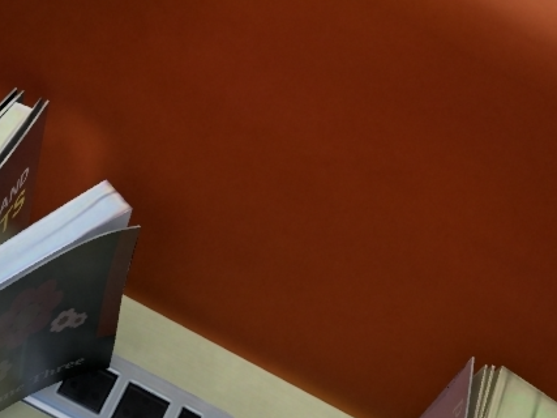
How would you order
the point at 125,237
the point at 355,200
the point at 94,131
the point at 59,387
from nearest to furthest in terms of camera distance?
the point at 125,237 < the point at 355,200 < the point at 94,131 < the point at 59,387

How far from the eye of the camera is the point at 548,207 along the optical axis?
436mm

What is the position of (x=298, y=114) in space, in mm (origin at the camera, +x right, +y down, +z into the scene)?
(11, -54, 445)

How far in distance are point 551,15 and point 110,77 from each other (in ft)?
0.827

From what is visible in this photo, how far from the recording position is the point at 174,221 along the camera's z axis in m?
0.558

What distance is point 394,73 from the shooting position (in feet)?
1.329

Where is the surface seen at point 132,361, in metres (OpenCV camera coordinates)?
(-0.118, 0.123, 0.608)

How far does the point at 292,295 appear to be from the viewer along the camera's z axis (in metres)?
0.575

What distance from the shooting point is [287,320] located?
1.971 feet

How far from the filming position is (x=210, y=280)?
59.6 cm

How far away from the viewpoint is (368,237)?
501 millimetres

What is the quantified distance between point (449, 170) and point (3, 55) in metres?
0.291

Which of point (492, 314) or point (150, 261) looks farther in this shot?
point (150, 261)

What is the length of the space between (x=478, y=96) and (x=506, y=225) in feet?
0.302

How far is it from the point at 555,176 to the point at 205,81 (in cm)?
19.8

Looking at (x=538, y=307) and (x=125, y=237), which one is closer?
(x=125, y=237)

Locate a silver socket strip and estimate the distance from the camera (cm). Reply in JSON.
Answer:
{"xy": [95, 402], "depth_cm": 57.6}

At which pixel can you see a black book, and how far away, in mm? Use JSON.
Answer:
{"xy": [77, 278], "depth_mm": 459}

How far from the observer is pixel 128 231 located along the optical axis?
44.6 cm
